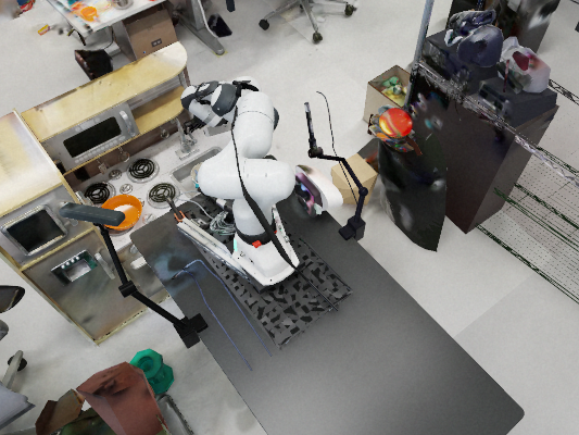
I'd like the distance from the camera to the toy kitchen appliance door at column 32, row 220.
about 5.2 ft
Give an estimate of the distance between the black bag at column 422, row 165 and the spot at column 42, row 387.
about 6.3 ft
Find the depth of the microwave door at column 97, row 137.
about 6.0 ft
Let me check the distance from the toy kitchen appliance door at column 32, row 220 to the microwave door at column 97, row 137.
about 1.3 ft
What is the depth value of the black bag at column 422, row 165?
about 7.0 ft
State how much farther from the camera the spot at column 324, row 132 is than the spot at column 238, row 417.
about 2.9 ft
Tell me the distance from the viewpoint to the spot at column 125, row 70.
about 6.1 ft
